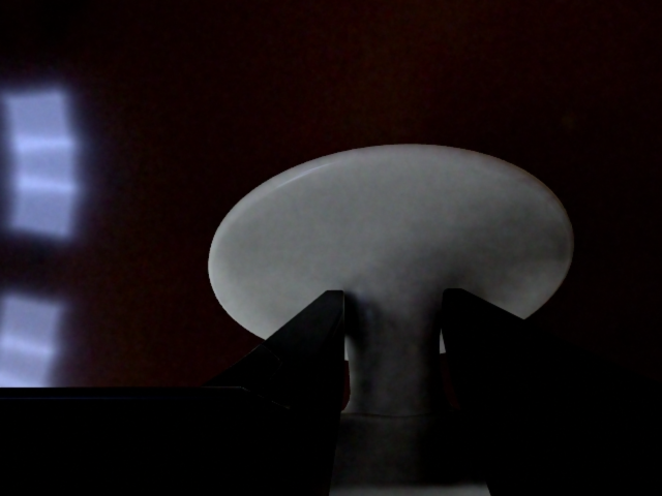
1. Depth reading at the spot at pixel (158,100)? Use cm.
18.9
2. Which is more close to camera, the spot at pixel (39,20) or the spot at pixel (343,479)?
spot at pixel (343,479)
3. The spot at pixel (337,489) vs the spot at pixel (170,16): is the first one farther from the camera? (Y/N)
N
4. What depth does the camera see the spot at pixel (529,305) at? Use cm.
12.8
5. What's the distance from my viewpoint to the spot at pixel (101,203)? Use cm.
19.2
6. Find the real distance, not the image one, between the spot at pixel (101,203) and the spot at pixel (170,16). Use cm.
7.8
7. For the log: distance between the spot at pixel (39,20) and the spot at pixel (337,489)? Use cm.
20.1
